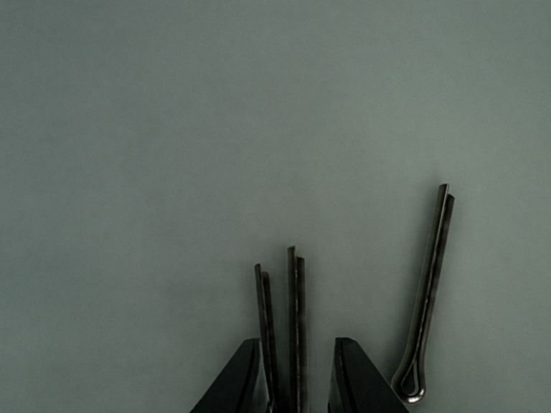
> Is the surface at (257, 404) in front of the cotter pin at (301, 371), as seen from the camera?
Yes
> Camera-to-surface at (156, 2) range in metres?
0.149m
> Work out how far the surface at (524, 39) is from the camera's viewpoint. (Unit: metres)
0.135m
